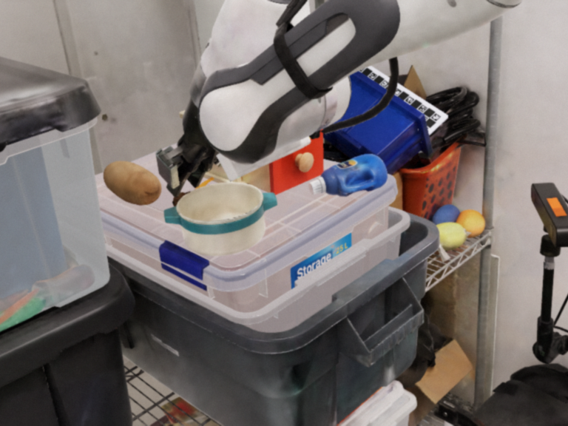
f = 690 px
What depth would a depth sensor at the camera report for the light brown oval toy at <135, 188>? It's 1088 millimetres away.
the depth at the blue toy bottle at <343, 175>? Around 1069 millimetres.
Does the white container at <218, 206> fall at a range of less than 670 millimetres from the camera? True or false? False
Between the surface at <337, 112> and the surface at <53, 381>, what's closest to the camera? The surface at <337, 112> sits closer.
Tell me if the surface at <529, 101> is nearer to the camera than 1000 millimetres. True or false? False
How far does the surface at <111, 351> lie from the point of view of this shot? About 1030 millimetres.
